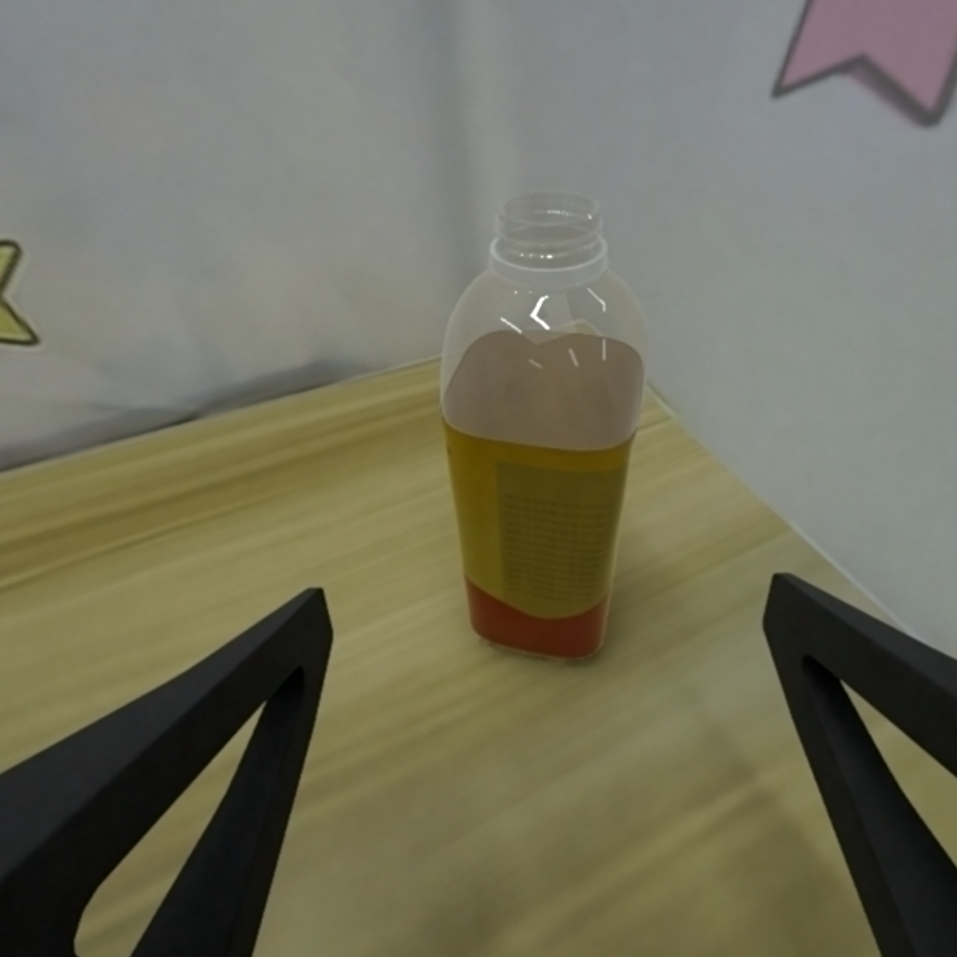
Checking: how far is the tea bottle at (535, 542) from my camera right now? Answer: About 16.8 cm
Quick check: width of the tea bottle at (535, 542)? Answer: About 5.3 cm
